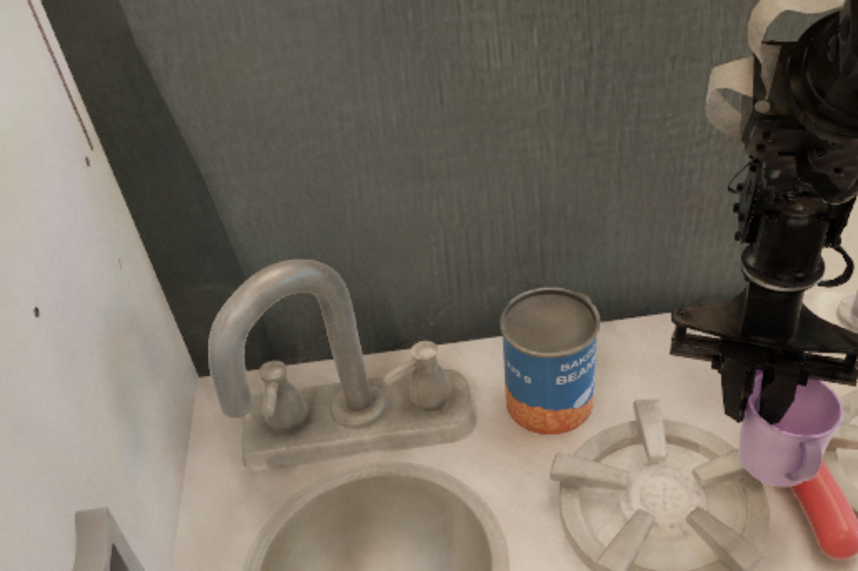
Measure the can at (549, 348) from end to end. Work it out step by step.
Real size ≈ 10.0 cm
Opposite edges: (549, 288), (549, 434)
Apparent size = 434 − 288 = 146 px
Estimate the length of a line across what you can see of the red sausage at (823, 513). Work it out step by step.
Real size ≈ 2.6 cm
Opposite edges: (809, 521), (849, 502)
Apparent size = √((849 − 809)² + (521 − 502)²) = 44 px
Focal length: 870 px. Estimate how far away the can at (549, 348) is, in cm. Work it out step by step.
Distance from the camera = focal length × real size ÷ apparent size = 870 × 10.0 ÷ 146 = 59.6 cm
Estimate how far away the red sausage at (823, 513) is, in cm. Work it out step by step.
Distance from the camera = focal length × real size ÷ apparent size = 870 × 2.6 ÷ 44 = 51.4 cm
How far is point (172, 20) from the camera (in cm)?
50.6
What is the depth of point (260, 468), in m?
0.582
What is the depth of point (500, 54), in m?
0.554
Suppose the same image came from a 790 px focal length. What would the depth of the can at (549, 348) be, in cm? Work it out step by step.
Distance from the camera = focal length × real size ÷ apparent size = 790 × 10.0 ÷ 146 = 54.1 cm
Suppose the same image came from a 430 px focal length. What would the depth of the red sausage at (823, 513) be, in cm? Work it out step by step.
Distance from the camera = focal length × real size ÷ apparent size = 430 × 2.6 ÷ 44 = 25.4 cm
